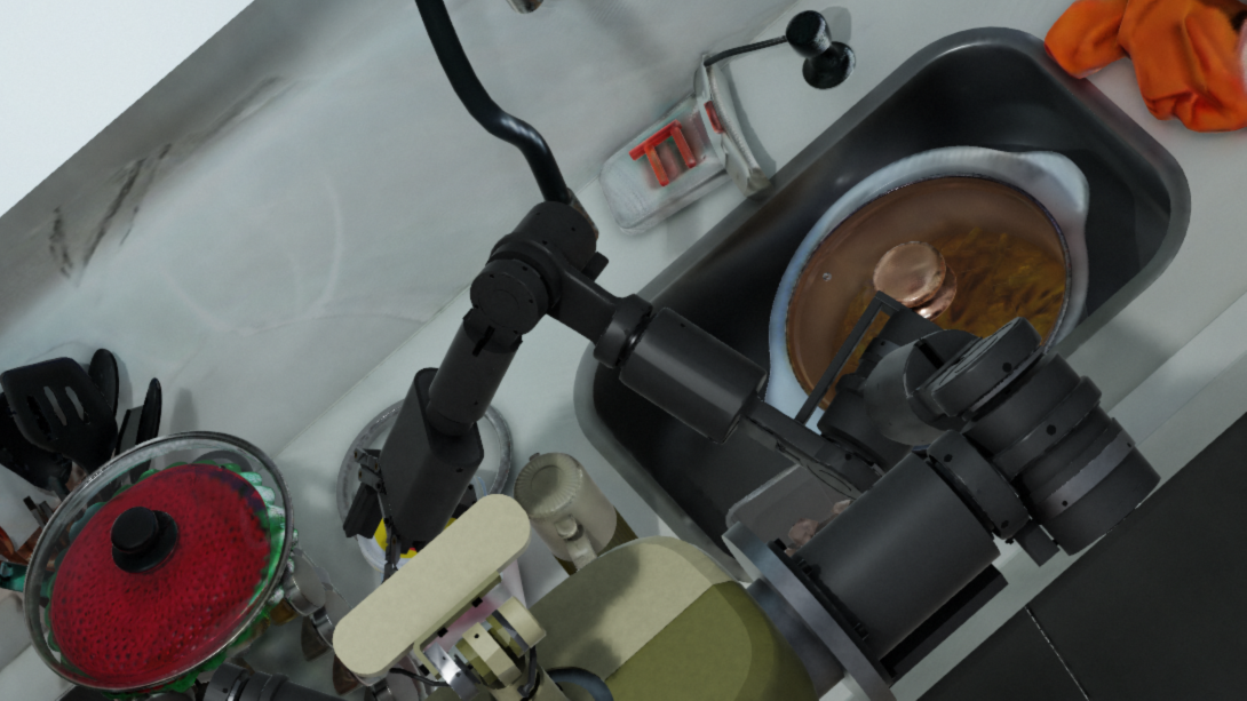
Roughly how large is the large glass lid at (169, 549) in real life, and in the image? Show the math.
Physical size: about 23.9 cm
Opposite edges: (50, 669), (265, 454)
Size in the image = sqrt((265 - 50)^2 + (669 - 454)^2) = 304 px
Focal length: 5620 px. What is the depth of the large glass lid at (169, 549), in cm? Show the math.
Depth = focal length * physical size / size in the image = 5620 * 23.9 / 304 = 441.8 cm
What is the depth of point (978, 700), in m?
4.54
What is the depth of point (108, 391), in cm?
462.5
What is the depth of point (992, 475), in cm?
382.2
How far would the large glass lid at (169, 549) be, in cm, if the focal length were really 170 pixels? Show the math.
Depth = focal length * physical size / size in the image = 170 * 23.9 / 304 = 13.4 cm
